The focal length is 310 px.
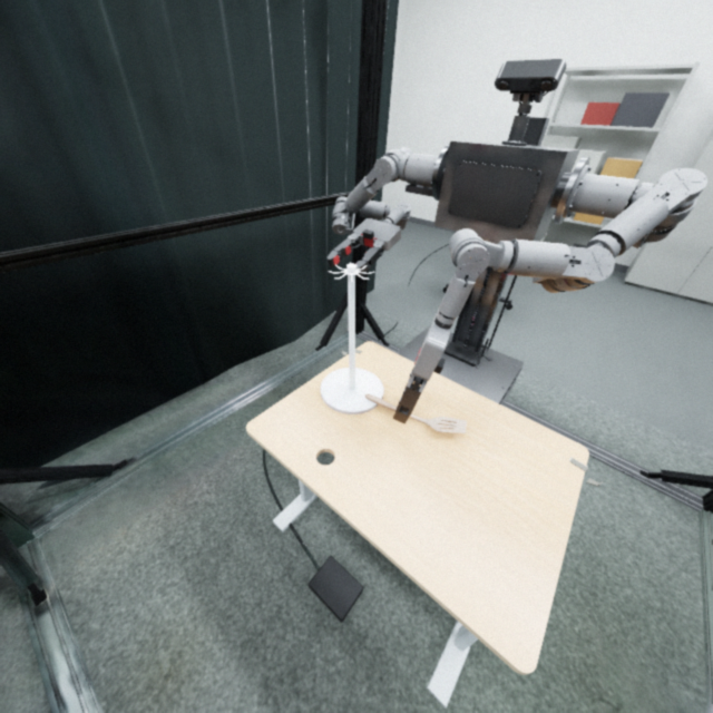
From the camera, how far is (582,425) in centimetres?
175.8

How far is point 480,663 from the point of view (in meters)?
0.962

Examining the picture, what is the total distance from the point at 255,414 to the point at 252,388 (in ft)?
0.660

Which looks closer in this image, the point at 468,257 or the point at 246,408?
the point at 468,257

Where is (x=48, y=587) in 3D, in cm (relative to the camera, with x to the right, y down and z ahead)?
(-104.4, 78.4, 104.7)

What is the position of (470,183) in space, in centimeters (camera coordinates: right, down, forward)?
(34.4, -52.1, 92.9)

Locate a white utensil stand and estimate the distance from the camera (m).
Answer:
(337,392), 0.996 m

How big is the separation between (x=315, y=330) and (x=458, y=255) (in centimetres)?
185.3

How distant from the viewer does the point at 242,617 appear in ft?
3.355

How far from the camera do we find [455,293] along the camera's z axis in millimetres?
660

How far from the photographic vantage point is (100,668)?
916 mm

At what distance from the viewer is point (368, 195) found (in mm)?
1191

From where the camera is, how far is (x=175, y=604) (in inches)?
41.04

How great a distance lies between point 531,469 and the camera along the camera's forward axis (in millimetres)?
818

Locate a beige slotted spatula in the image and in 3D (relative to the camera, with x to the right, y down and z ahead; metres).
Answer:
(458, 428), at (0.289, 0.204, 0.876)

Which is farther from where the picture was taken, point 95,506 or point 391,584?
point 95,506

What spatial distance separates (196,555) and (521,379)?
6.594ft

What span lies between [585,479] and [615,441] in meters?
0.381

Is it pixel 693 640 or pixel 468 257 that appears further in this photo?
pixel 693 640
